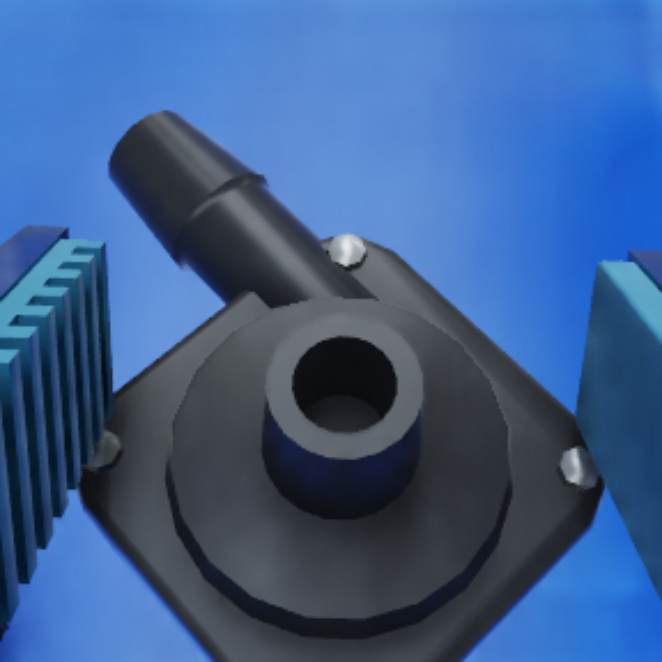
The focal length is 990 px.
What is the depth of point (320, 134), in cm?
27.8
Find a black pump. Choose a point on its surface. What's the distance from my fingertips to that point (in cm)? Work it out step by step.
Where the fingertips would meet: pixel (344, 331), depth ~ 8.8 cm
Black pump: pixel (371, 543), depth ~ 8.3 cm
Ahead = object depth - fingertip depth = 8.3 - 8.8 = -0.5 cm
Right of the fingertips ~ 0.2 cm
Down from the fingertips ~ 1.8 cm
Distance = sqrt(ahead**2 + right**2 + down**2) = sqrt((-0.5)**2 + 0.2**2 + 1.8**2) = 1.9 cm
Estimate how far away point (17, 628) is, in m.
0.211
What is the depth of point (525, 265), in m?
0.259
